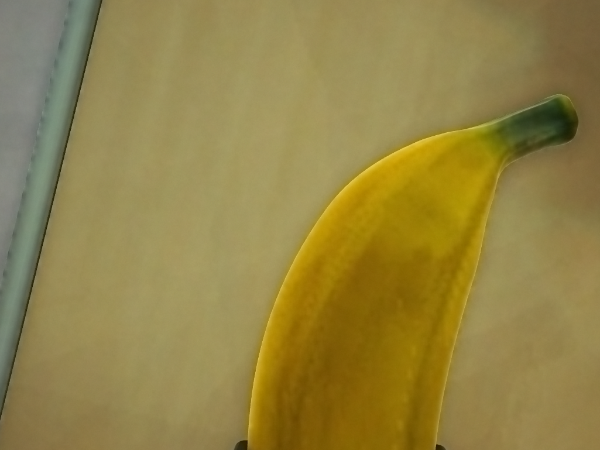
How far are the yellow banana seen at (x=406, y=215) and point (x=534, y=98) from each other?
(a) 0.057 m
(b) 0.094 m
(c) 0.021 m
(d) 0.034 m
(b)
Distance between point (x=62, y=11) and point (x=57, y=57) please
(a) 0.032 m
(b) 0.065 m
(b)
What distance is there between point (x=2, y=119) and point (x=81, y=373)?
(a) 0.065 m
(b) 0.108 m
(c) 0.292 m
(d) 0.177 m
(b)
Say the depth of the yellow banana seen at (x=406, y=215).
(a) 0.066 m
(b) 0.124 m
(c) 0.234 m
(d) 0.440 m
(b)
Depth estimate for point (x=459, y=63), please.
(a) 0.105 m
(b) 0.197 m
(b)
Measure point (x=459, y=63) to point (x=103, y=447), straight line.
(a) 0.150 m
(b) 0.099 m
(c) 0.065 m
(a)
